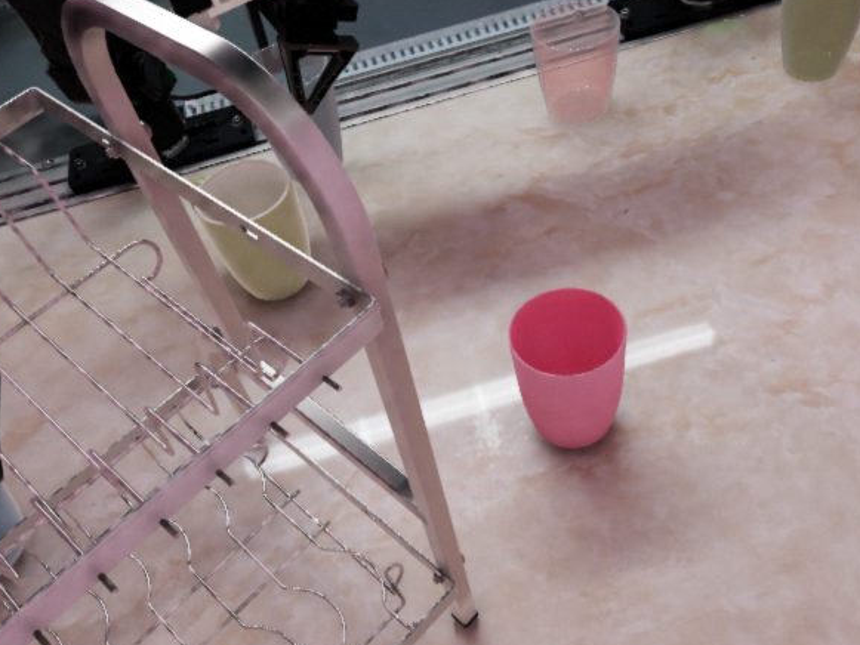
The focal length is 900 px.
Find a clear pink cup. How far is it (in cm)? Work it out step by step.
Position in the image: (583, 39)
Edge pixels: (575, 1), (575, 125)
Size in the image = 125 − 1 = 124 px
True size ≈ 11.4 cm
Distance from the camera = focal length × true size / size in the image = 900 × 11.4 / 124 = 82.7 cm
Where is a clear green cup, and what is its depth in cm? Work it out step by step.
Position in the image: (811, 28)
Edge pixels: (781, 4), (859, 24)
Size in the image = √((859 − 781)² + (24 − 4)²) = 81 px
True size ≈ 7.2 cm
Distance from the camera = focal length × true size / size in the image = 900 × 7.2 / 81 = 80.0 cm
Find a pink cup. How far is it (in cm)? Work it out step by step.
Position in the image: (572, 409)
Edge pixels: (567, 287), (567, 447)
Size in the image = 447 − 287 = 160 px
True size ≈ 11.6 cm
Distance from the camera = focal length × true size / size in the image = 900 × 11.6 / 160 = 65.2 cm
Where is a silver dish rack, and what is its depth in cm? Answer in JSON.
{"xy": [187, 36], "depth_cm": 29.4}
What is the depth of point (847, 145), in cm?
81.3
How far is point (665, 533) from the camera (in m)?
0.609
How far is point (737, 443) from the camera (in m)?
0.643
